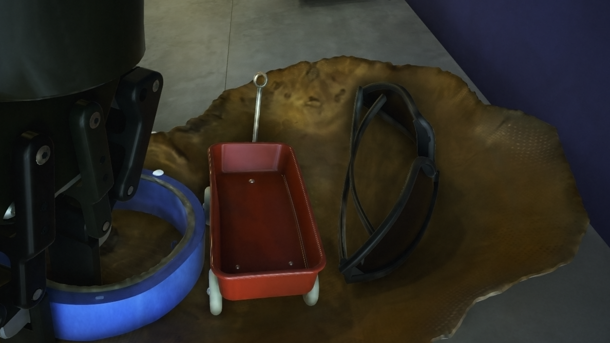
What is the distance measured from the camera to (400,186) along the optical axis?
11.45 inches

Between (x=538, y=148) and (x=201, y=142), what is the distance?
19.3 cm

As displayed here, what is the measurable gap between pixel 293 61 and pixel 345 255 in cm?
30.4

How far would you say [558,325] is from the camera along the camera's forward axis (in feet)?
0.746

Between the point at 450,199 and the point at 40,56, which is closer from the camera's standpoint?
the point at 40,56

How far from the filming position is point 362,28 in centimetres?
54.2

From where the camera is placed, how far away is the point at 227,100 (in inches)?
13.12

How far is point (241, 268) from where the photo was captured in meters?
0.219

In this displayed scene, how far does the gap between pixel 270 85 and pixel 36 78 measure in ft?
0.783

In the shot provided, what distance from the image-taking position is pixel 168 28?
1.981 feet

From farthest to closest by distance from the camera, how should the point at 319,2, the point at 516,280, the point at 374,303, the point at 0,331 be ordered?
the point at 319,2
the point at 374,303
the point at 516,280
the point at 0,331

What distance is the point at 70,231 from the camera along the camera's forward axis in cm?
20.2

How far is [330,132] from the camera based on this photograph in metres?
0.322

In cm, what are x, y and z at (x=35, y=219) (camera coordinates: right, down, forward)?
(-8.4, 1.5, 14.9)

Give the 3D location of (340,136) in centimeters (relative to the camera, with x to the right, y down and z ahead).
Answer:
(2.4, -2.4, 32.2)

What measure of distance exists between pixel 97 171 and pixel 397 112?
7.55 inches

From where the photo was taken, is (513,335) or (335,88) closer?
(513,335)
